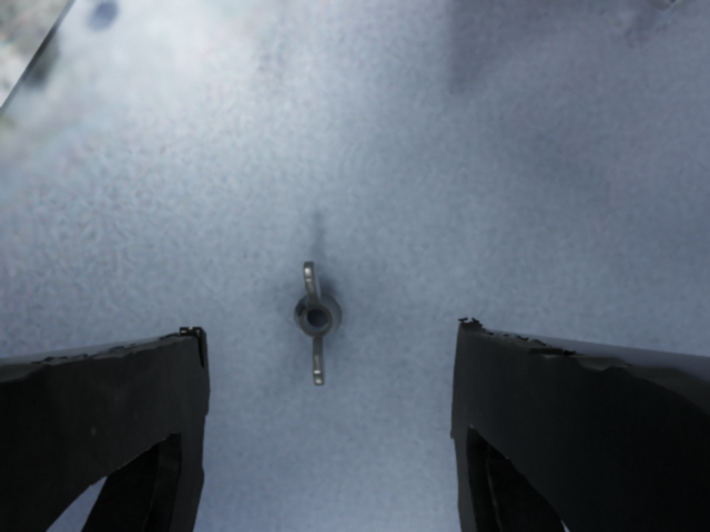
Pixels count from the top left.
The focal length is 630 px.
Question: How far is pixel <246, 100> from where the picture was taken (centimeters)? Number only.
Answer: 11.9

Question: How far do you reckon pixel <364, 6> is from pixel <362, 71> (centimeters)? Number only.
Answer: 1.2

Question: Where along the depth axis is pixel <269, 248>, counting from the camera (centimeters)? Number only.
Answer: 12.2

